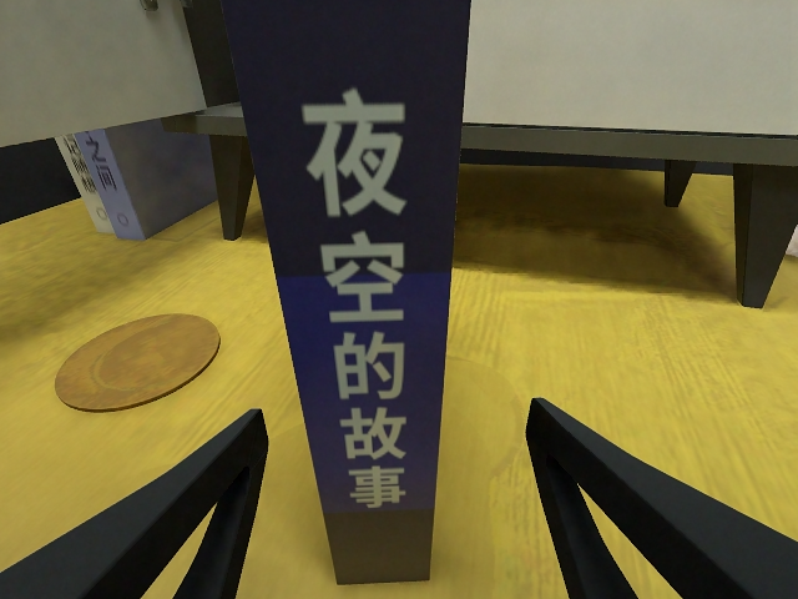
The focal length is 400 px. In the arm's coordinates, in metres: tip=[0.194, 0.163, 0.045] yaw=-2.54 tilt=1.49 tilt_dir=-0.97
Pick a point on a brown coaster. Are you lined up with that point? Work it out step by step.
Brown coaster: at (166, 353)
Where the gripper would land, going straight down: (398, 579)
Error right in the image ≈ -0.159 m
Error up in the image ≈ 0.143 m
Image right, in the arm's axes = (cos(yaw), sin(yaw)) = (cos(-2.54), sin(-2.54)) = (-0.824, -0.566)
Image up, in the arm's axes = (-sin(yaw), cos(yaw)) = (0.566, -0.824)
Move = error right × image right + error up × image up = -0.159 × (-0.824, -0.566) + 0.143 × (0.566, -0.824) = (0.212, -0.028) m
Goal = tip + move = (0.194, 0.163) + (0.212, -0.028) = (0.406, 0.135) m
Length of the move = √(0.212² + (-0.028)²) = 0.214 m
Lined up (within 0.02 m)? 0.214 ≥ 0.02, so no
